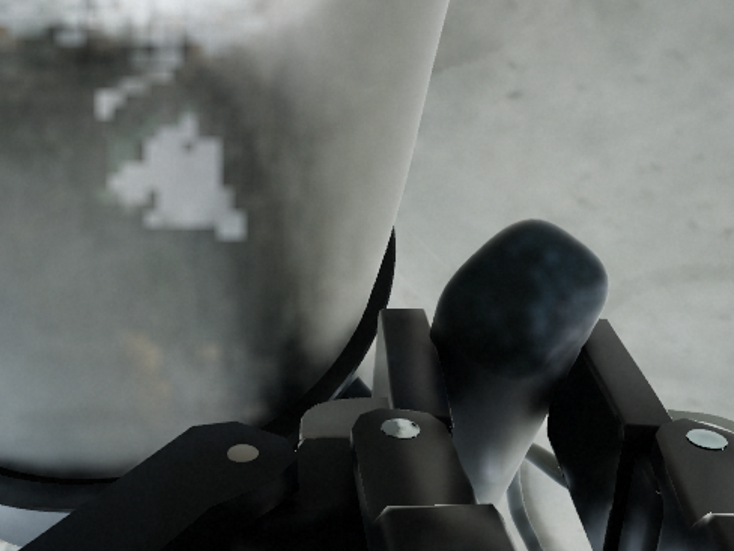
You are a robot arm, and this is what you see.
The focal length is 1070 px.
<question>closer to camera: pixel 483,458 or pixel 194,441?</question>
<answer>pixel 194,441</answer>
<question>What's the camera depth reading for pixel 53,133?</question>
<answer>4.7 inches</answer>
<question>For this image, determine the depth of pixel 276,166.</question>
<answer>5.7 inches</answer>
